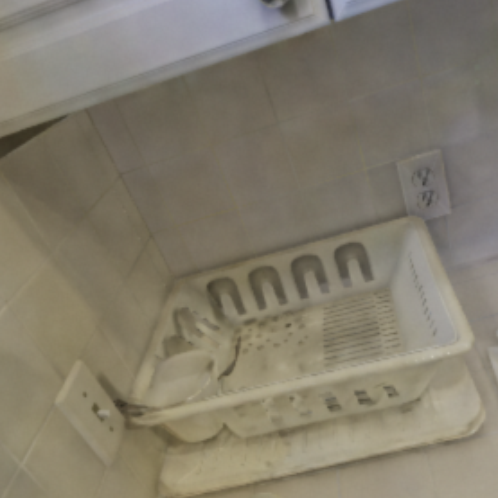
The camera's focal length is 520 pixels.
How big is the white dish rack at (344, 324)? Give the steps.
Physical span ≈ 44.9 cm
Opposite edges: (131, 389), (458, 300)
Apparent span = √((458 - 131)² + (389 - 300)²) = 339 px
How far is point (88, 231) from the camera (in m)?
0.701
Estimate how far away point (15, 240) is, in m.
0.552
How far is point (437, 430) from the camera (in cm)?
65.3
